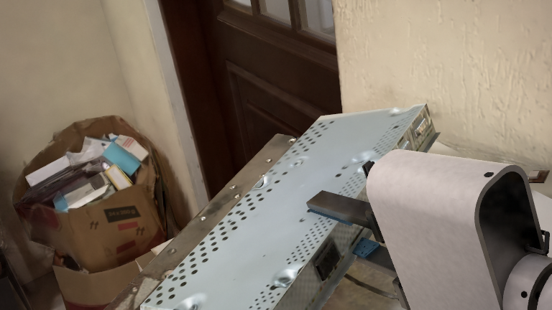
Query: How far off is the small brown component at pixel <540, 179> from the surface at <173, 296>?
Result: 0.389 m
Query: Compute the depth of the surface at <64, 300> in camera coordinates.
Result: 1.965 m
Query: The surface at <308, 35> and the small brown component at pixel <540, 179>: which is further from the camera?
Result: the surface at <308, 35>
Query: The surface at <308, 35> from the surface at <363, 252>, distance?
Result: 0.857 m
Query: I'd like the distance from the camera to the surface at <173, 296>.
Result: 0.465 m
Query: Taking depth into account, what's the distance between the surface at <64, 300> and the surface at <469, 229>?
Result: 1.881 m
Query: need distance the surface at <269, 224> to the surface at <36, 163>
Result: 1.627 m
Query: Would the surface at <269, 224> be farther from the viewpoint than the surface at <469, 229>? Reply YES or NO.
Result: YES
